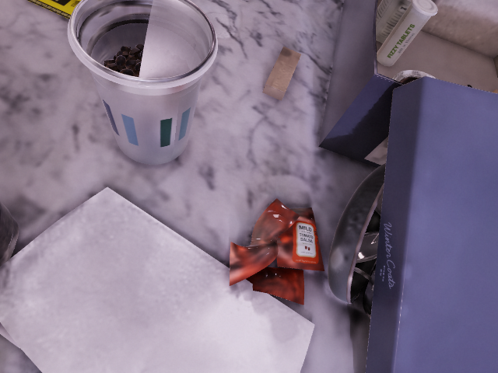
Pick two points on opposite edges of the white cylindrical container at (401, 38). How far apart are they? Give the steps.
Physical size ≈ 2.8 cm
Edges: (392, 30), (410, 43)
Apparent size = √((410 - 392)² + (43 - 30)²) = 22 px
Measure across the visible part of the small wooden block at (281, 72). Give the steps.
Physical size ≈ 2.5 cm
Edges: (272, 69), (291, 77)
Apparent size = √((291 - 272)² + (77 - 69)²) = 21 px
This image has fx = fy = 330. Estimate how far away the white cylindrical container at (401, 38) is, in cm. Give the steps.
Distance = focal length · physical size / apparent size = 330 · 2.8 / 22 = 42.0 cm
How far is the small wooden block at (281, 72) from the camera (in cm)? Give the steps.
Distance = focal length · physical size / apparent size = 330 · 2.5 / 21 = 39.3 cm
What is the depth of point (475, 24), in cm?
50.2
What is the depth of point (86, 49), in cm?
23.2
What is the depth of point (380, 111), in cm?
30.3
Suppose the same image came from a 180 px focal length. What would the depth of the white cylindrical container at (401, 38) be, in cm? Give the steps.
Distance = focal length · physical size / apparent size = 180 · 2.8 / 22 = 22.9 cm
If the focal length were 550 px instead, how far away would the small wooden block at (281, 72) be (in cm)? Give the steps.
Distance = focal length · physical size / apparent size = 550 · 2.5 / 21 = 65.5 cm
